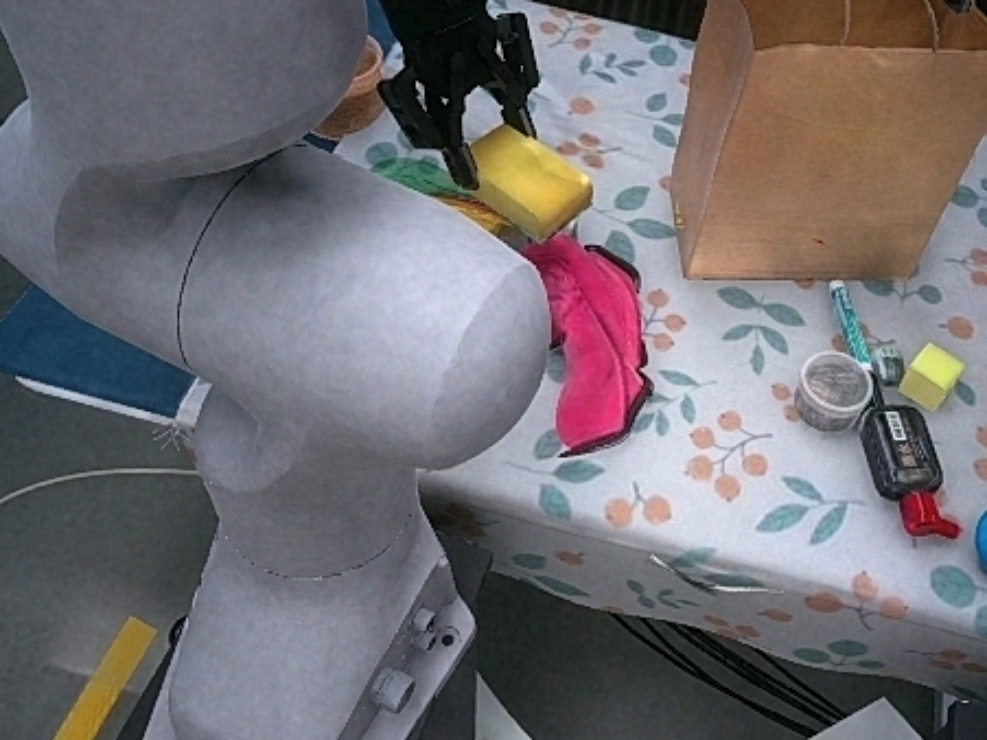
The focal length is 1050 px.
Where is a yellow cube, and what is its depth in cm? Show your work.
Location: (922, 382)
Edge pixels: (914, 400), (946, 352)
Size in pixels = √((946 - 914)² + (400 - 352)²) = 58 px
Real size ≈ 4.7 cm
Depth = focal length × real size / size in pixels = 1050 × 4.7 / 58 = 85.1 cm
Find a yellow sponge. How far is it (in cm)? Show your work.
Location: (500, 158)
Edge pixels: (500, 216), (549, 149)
Size in pixels = √((549 - 500)² + (216 - 149)²) = 83 px
Real size ≈ 6.9 cm
Depth = focal length × real size / size in pixels = 1050 × 6.9 / 83 = 87.3 cm
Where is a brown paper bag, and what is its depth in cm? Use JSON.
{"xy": [889, 97], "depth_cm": 78.7}
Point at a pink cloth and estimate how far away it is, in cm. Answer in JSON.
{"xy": [596, 373], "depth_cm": 83.4}
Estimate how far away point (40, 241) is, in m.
0.410
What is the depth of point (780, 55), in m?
0.749
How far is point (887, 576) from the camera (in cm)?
77.3
